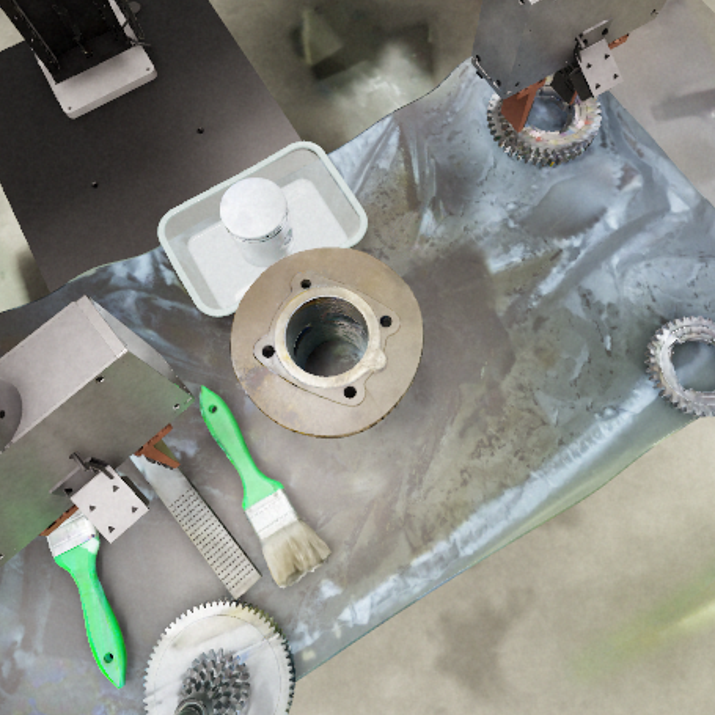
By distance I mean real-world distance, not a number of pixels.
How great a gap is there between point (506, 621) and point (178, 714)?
0.879 meters

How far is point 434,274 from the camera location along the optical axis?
0.500 metres

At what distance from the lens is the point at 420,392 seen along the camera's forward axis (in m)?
0.475

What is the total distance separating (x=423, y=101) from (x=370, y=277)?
26.7cm

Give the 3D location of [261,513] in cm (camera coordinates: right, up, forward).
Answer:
(-7.7, -12.4, 44.2)

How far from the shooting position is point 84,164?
89.4cm

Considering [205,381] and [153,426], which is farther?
[205,381]

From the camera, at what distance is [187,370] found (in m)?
0.483

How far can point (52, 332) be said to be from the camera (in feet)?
0.870

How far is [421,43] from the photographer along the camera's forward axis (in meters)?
1.403

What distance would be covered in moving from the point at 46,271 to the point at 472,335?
70.4 cm

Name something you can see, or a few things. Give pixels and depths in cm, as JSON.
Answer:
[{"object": "green paintbrush", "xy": [288, 541], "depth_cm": 43.7}, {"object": "brown metal cylinder", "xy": [365, 319], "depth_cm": 37.2}, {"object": "silver piston", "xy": [267, 236], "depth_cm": 44.8}]

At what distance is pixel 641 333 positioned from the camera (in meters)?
0.483

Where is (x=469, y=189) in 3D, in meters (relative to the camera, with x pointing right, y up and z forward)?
(0.106, 0.161, 0.521)

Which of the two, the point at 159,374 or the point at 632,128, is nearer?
the point at 159,374

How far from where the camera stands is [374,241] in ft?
1.672

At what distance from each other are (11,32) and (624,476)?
1.888 metres

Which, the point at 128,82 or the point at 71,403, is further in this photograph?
the point at 128,82
